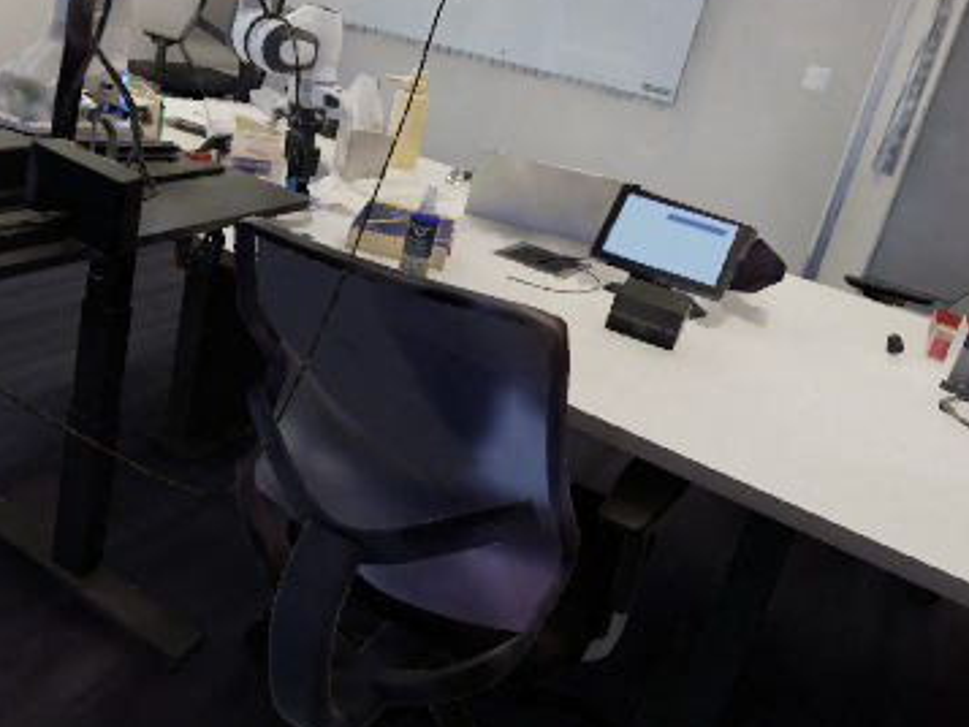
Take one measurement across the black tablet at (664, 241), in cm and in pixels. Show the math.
Real size ≈ 25.8 cm
Edge pixels: (605, 222), (738, 267)
Apparent size = √((738 - 605)² + (267 - 222)²) = 140 px
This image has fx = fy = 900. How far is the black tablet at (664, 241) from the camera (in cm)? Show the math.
Depth = focal length · real size / apparent size = 900 · 25.8 / 140 = 165.9 cm
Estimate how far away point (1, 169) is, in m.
1.053
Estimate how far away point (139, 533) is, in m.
1.942
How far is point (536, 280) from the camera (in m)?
1.705
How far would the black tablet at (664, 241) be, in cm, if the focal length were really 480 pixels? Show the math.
Depth = focal length · real size / apparent size = 480 · 25.8 / 140 = 88.5 cm
